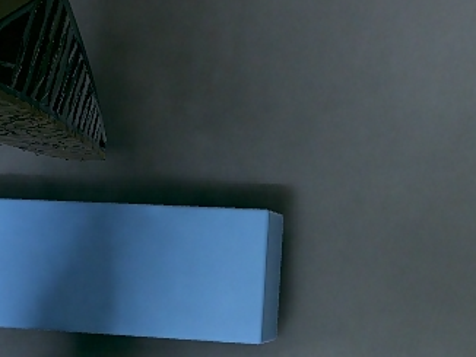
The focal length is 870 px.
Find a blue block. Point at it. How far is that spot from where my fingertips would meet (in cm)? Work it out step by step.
Where the fingertips would meet: pixel (82, 265), depth ≈ 19.9 cm
Blue block: pixel (212, 286), depth ≈ 18.4 cm
Ahead = object depth - fingertip depth = 18.4 - 19.9 = -1.5 cm
Right of the fingertips ≈ 3.2 cm
Down from the fingertips ≈ 0.4 cm
Straight-line distance = √(ahead² + right² + down²) = √((-1.5)² + 3.2² + 0.4²) = 3.6 cm
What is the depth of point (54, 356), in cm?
20.4
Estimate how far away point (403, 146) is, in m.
0.195
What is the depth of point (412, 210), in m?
0.193
